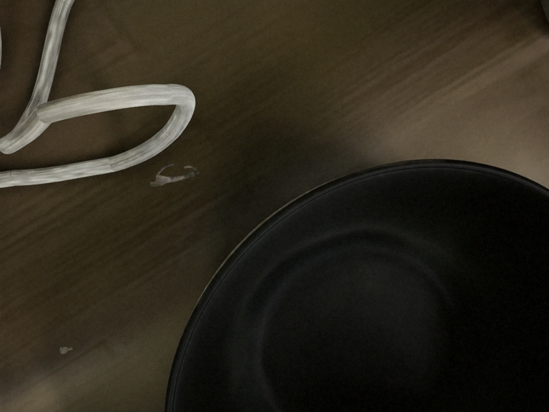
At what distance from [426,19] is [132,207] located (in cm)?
14.8

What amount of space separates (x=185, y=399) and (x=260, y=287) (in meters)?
0.058

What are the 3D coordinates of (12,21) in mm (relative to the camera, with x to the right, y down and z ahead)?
(-102, -72, 238)

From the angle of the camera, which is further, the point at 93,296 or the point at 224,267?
the point at 93,296

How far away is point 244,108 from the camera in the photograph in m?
0.256

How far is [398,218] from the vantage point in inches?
9.98

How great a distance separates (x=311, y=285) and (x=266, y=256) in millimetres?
34

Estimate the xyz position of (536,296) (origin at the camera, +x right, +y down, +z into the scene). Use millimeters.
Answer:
(107, 37, 250)

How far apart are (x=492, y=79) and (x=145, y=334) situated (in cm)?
18.8

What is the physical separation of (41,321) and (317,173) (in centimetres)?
13.2

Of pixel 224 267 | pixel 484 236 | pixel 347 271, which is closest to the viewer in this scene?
pixel 224 267

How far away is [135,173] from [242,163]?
0.045 metres

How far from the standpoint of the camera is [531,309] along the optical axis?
0.834ft

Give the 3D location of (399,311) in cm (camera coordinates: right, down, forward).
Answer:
(5.6, 4.7, 27.5)

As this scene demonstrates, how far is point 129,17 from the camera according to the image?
24.4 cm

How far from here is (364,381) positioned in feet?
0.909

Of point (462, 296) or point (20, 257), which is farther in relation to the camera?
point (462, 296)

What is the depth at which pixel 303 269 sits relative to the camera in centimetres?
26.5

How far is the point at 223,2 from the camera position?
249 millimetres

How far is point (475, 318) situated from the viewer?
0.898 ft

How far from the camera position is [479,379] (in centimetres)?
27.5

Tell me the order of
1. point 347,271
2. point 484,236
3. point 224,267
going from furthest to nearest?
1. point 347,271
2. point 484,236
3. point 224,267
